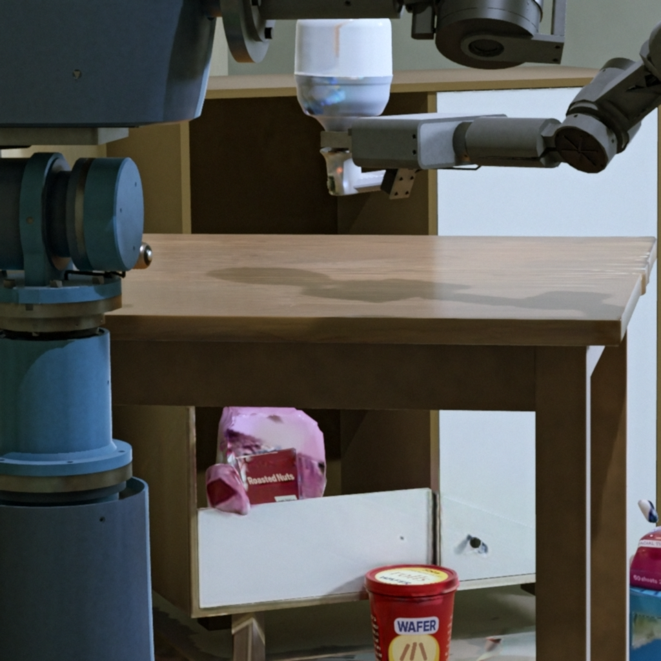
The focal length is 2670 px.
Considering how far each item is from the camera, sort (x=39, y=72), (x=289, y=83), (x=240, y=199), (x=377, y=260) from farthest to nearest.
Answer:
(x=240, y=199) > (x=289, y=83) > (x=377, y=260) > (x=39, y=72)

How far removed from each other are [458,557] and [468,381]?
67.22 inches

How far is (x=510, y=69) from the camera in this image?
4.44 m

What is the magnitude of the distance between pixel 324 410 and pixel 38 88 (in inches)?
91.98

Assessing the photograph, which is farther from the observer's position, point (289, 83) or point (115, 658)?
point (289, 83)

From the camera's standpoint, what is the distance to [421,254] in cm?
296.0

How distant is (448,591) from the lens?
4.02 meters

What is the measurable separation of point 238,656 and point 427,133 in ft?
5.78

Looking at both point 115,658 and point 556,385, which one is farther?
point 556,385

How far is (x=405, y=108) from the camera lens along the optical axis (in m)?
4.15

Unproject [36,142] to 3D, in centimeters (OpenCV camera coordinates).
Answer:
(-24.6, -15.7, 223.2)

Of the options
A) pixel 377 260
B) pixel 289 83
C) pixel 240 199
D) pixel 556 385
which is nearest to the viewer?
pixel 556 385

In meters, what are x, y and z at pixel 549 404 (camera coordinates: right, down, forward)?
(0.202, 0.068, 2.476)

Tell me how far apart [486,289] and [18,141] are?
59.6 centimetres

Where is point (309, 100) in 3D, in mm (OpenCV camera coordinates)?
(-20, -223, 2595)

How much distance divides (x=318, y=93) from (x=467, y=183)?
5.026 feet

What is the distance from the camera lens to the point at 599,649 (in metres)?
3.11

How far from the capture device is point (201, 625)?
4.43 metres

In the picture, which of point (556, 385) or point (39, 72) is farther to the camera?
point (556, 385)

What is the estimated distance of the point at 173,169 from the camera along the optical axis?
13.024 ft

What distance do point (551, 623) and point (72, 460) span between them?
51.1 cm

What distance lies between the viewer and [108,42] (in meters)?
2.18

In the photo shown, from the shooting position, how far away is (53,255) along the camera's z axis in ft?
7.46
